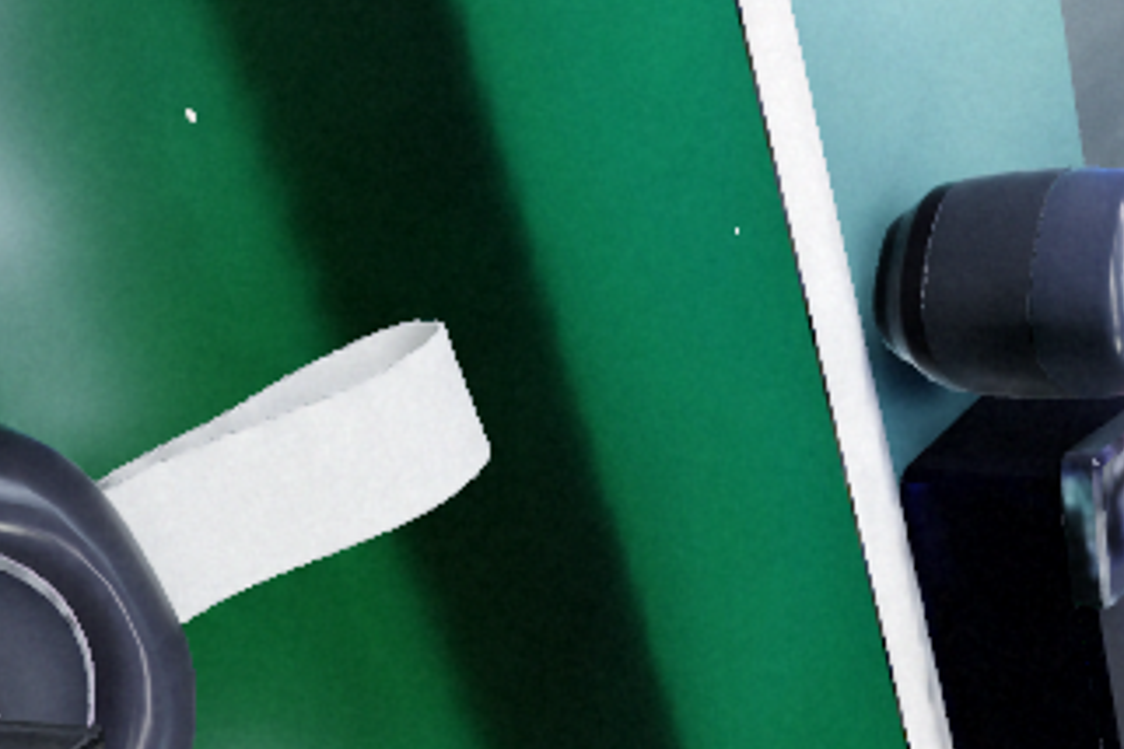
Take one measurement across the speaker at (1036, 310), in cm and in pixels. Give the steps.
Actual size ~ 11.7 cm
Edges: (1036, 168), (1036, 399)
Apparent size = 399 - 168 = 231 px
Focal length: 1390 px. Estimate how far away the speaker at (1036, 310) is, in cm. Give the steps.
Distance = focal length * actual size / apparent size = 1390 * 11.7 / 231 = 70.4 cm
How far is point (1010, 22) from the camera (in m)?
0.85
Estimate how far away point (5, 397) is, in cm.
40.5
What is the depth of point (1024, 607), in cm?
75.5
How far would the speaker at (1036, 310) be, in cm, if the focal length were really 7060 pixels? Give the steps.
Distance = focal length * actual size / apparent size = 7060 * 11.7 / 231 = 357.6 cm
